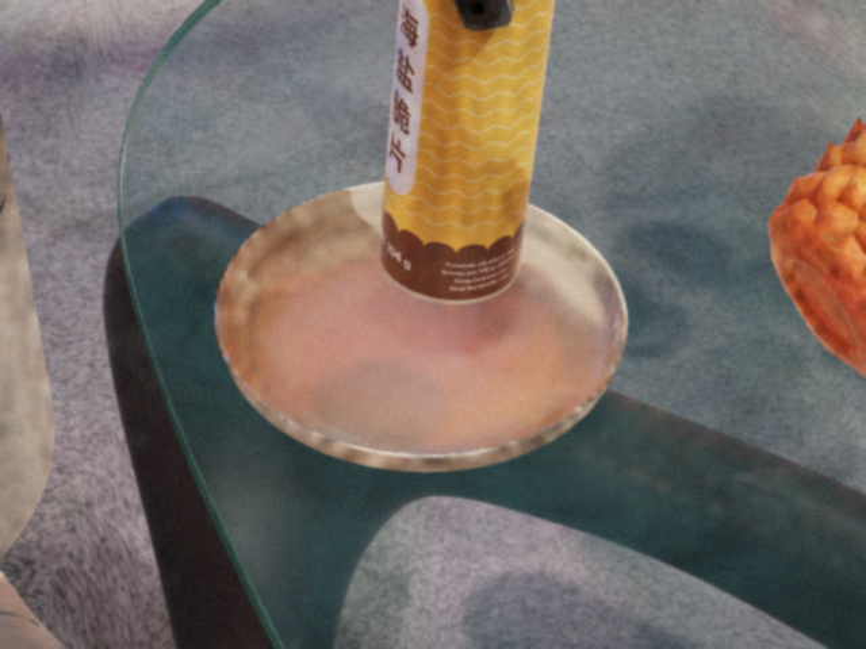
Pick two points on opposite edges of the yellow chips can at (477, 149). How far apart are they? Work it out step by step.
Physical size ≈ 6.6 cm
Edges: (388, 142), (534, 155)
Size in the image = √((534 − 388)² + (155 − 142)²) = 147 px
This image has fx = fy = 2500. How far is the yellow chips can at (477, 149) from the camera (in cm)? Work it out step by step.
Depth = focal length × physical size ÷ size in the image = 2500 × 6.6 ÷ 147 = 112.2 cm
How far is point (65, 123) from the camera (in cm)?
195.5
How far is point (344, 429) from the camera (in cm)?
115.4
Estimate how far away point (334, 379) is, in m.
1.180
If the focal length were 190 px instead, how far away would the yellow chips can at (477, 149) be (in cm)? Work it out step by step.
Depth = focal length × physical size ÷ size in the image = 190 × 6.6 ÷ 147 = 8.5 cm
